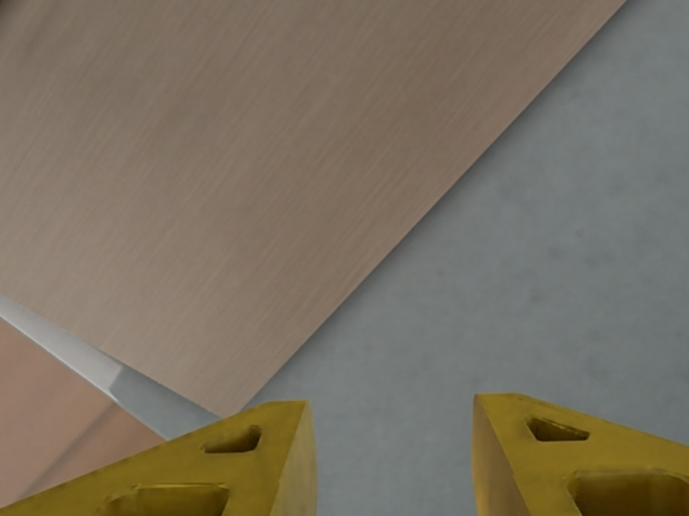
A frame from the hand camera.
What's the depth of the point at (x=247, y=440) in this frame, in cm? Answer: 8.5cm
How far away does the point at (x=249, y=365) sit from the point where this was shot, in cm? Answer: 23.6cm
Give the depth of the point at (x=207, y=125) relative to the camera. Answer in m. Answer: 0.205m
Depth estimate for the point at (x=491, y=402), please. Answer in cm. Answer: 8.8cm
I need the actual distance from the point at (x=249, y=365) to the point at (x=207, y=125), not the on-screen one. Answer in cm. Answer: 7.3cm
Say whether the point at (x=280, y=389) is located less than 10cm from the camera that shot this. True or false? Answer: false
